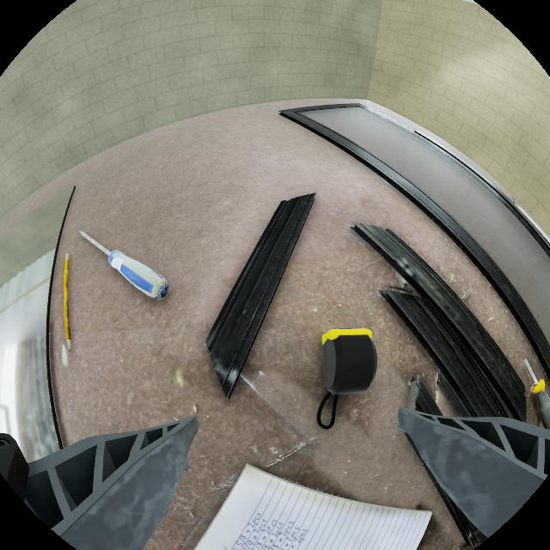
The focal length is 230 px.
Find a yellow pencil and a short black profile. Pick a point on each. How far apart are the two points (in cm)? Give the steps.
Yellow pencil: at (67, 322), depth ≈ 22.5 cm
Short black profile: at (229, 358), depth ≈ 21.0 cm
Difference across the image ≈ 24.0 cm
Depth difference = 22.5 − 21.0 = 1.5 cm
Total distance = √(difference across the image² + depth difference²) = √(24.0² + 1.5²) = 24.0 cm
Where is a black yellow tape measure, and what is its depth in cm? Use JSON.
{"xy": [352, 362], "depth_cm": 16.6}
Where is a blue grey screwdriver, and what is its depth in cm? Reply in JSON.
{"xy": [133, 270], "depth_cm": 24.6}
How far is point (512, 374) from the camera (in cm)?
17.9
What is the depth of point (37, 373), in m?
0.18
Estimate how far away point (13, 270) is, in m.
0.27
